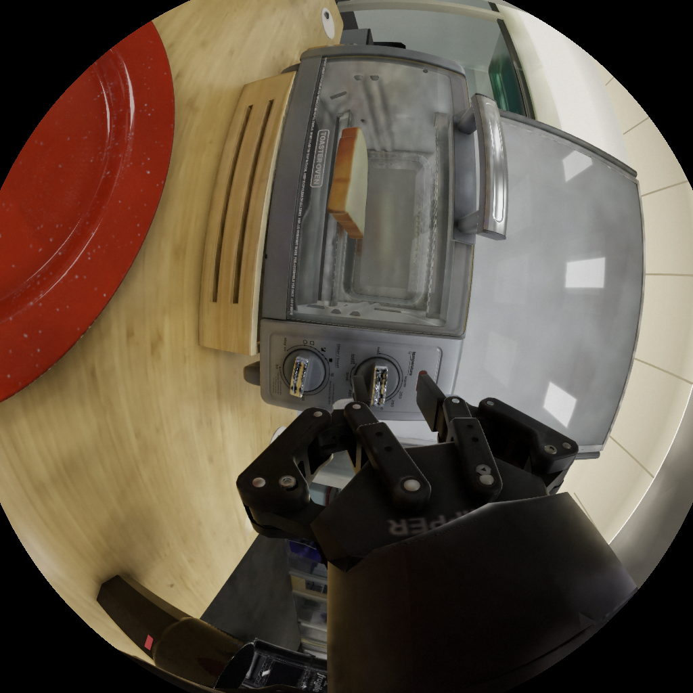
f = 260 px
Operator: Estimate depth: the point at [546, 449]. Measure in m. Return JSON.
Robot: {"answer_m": 0.076}
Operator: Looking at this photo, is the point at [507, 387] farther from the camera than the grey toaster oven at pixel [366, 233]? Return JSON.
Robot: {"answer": true}
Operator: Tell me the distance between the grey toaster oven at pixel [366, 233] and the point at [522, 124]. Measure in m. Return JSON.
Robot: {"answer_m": 0.802}
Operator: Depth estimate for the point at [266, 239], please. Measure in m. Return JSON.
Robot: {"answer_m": 0.218}
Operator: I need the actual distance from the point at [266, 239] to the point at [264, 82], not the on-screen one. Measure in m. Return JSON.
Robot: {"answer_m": 0.192}
